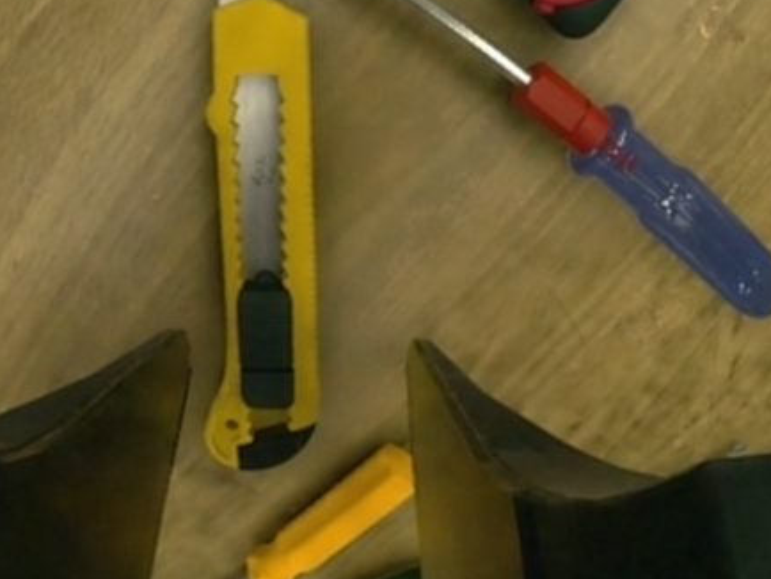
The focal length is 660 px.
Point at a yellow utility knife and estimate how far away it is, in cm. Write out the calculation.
Pixel: (279, 395)
Edge pixels: (222, 223), (314, 224)
Span in the image = √((314 - 222)² + (224 - 223)²) = 92 px
Physical span ≈ 2.2 cm
Depth = focal length · physical span / span in the image = 660 · 2.2 / 92 = 15.8 cm
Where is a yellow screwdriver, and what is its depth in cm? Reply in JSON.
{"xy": [340, 503], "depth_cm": 18.9}
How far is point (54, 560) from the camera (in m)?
0.076
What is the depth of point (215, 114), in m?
0.148
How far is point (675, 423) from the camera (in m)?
0.196
